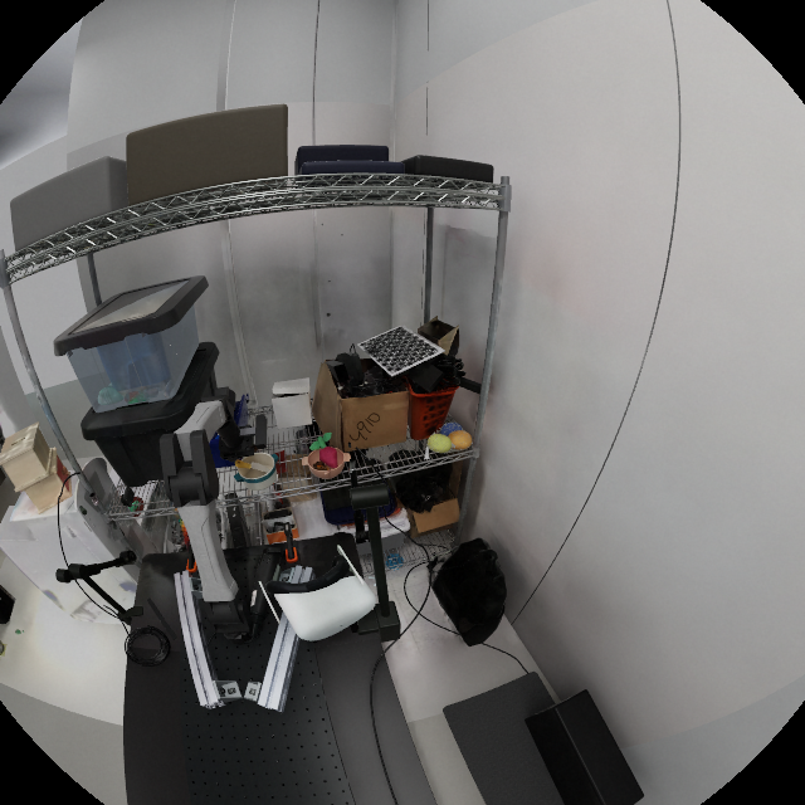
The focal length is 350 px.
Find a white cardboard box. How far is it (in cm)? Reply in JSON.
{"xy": [296, 399], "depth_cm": 123.4}
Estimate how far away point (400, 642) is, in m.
1.213
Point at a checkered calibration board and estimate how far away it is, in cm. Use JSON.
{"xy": [398, 350], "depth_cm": 116.5}
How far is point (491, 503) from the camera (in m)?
1.310
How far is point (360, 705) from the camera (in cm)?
46.7
